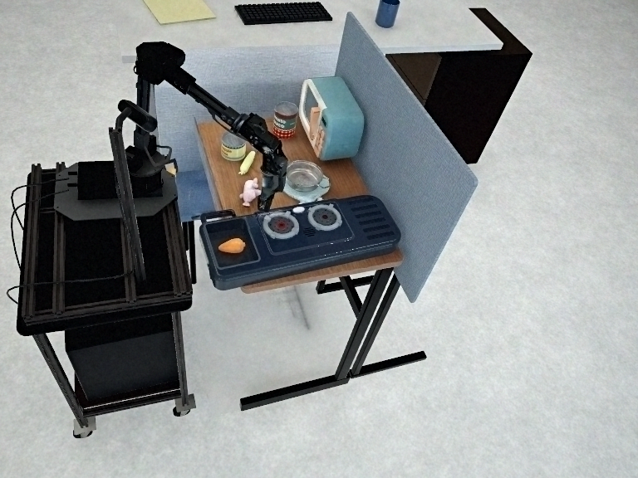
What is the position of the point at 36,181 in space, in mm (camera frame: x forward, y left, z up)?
(1269, 701, 143)

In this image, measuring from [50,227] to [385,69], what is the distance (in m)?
0.896

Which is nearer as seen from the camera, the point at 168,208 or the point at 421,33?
the point at 168,208

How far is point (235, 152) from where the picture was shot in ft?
4.421

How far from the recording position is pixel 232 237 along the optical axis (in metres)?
1.187

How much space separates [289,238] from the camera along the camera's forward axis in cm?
116.7

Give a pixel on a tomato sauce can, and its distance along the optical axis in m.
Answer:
(284, 113), 1.423 m

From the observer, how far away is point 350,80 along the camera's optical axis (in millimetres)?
1417

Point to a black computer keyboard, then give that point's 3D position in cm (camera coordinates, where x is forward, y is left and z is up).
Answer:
[251,11], at (193.0, 25.6, 86.2)

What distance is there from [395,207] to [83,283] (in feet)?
2.495

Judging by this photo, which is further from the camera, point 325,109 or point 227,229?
point 325,109

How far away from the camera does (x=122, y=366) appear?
137.3 cm

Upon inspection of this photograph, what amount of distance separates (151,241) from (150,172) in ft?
0.557

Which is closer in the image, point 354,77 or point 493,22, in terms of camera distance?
point 354,77

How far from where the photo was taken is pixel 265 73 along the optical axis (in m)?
1.539

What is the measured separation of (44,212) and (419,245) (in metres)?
0.907

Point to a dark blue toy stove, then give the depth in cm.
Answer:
(314,239), 117.7 cm

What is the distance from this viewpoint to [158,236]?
4.159ft

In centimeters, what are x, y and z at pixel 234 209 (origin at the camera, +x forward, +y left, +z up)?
(126.1, 20.8, 7.3)

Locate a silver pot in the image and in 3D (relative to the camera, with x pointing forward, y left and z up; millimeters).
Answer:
[307,174], at (1374, 30, 173)

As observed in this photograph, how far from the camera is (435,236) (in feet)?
3.758
